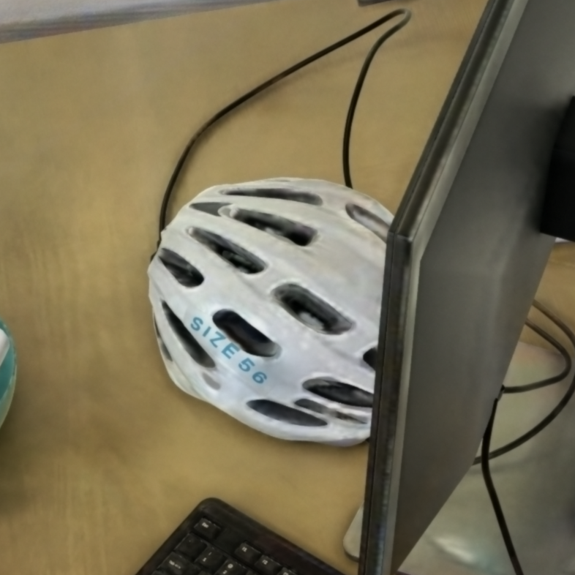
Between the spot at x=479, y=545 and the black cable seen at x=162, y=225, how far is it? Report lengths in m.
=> about 0.41 m
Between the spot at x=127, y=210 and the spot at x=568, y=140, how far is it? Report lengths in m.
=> about 0.59 m
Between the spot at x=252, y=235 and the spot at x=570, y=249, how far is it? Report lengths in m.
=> about 0.30 m
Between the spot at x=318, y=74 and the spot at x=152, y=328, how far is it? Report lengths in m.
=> about 0.33 m
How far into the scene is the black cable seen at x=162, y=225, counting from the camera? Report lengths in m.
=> about 1.89 m
